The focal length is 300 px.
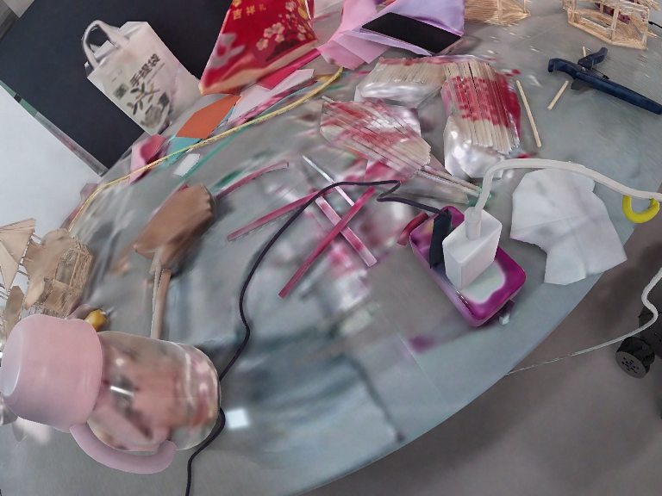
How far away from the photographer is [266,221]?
358 mm

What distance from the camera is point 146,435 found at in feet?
0.62

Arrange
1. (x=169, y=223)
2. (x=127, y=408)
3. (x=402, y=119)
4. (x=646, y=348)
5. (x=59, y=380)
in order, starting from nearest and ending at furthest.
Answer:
(x=59, y=380), (x=127, y=408), (x=402, y=119), (x=169, y=223), (x=646, y=348)

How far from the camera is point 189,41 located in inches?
25.63

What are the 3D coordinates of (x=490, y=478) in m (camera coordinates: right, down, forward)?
(0.492, 0.714, 0.631)

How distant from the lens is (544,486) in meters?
0.54

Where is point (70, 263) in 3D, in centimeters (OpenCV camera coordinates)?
(-70.7, 4.3, 58.8)

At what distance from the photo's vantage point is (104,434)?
16.7 cm

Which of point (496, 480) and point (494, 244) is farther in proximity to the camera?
point (496, 480)

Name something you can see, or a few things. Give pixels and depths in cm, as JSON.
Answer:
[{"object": "stick models", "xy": [40, 263], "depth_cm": 41.7}, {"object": "white cable", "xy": [492, 170], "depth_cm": 12.5}, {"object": "pink water bottle", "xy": [161, 407], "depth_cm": 20.6}, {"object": "white shopping bag", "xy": [129, 55], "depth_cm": 50.1}, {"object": "white tissue", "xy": [565, 222], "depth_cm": 22.4}]

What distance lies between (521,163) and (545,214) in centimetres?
16.7

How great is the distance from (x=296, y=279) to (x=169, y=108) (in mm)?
653

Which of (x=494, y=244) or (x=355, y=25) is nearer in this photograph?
(x=494, y=244)

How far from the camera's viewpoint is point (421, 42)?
398mm

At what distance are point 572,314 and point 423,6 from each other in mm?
988

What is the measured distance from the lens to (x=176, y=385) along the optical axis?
0.23 metres

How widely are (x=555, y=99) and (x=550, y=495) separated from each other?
107.6 cm

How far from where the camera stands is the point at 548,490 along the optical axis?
52.5cm
